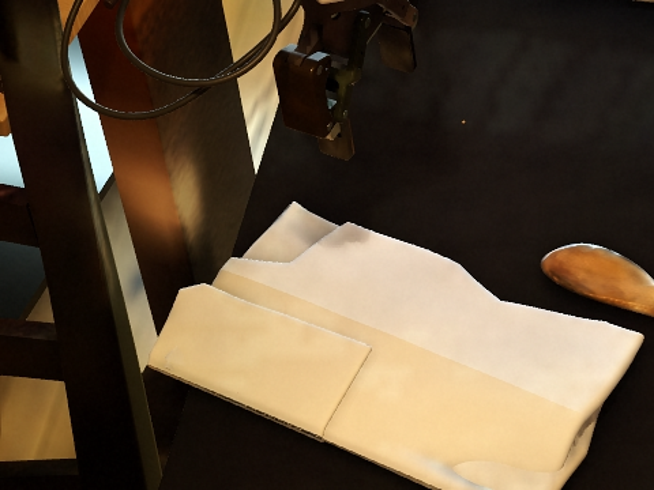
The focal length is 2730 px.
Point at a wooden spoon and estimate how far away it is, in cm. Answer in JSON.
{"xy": [597, 278], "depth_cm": 182.1}
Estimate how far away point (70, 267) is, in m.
1.804
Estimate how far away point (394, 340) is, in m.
1.773
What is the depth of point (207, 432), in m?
1.780
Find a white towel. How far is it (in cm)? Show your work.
Position in the image: (296, 325)
Edges: (212, 284), (592, 433)
Size in pixels = sqrt((592 - 212)^2 + (433 - 284)^2) = 408 px
Physical size ≈ 27.5 cm
Depth = focal length * physical size / size in pixels = 2730 * 27.5 / 408 = 184.0 cm
